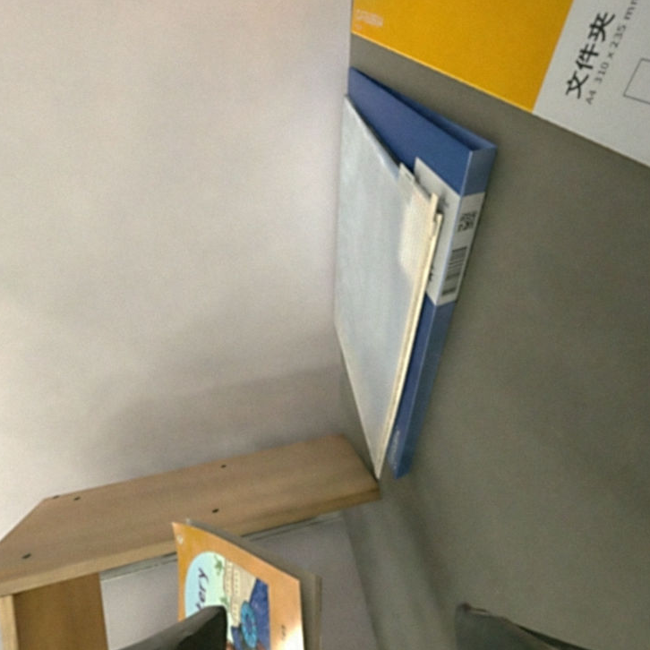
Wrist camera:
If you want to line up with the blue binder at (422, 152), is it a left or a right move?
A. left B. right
B
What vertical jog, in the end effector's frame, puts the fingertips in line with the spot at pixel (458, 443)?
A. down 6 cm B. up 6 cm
A
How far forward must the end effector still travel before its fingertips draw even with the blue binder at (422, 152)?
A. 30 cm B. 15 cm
B
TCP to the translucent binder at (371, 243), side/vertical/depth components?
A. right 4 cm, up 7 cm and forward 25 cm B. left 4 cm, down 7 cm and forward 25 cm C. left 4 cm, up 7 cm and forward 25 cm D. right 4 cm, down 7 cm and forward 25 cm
A
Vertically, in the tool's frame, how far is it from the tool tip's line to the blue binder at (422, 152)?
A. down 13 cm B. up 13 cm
B
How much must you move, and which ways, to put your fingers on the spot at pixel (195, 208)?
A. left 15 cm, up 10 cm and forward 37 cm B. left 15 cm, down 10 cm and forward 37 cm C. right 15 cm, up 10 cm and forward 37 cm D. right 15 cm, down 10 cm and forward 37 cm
A
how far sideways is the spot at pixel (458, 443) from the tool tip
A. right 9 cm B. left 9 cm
A
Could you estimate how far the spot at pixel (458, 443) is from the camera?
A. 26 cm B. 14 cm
A
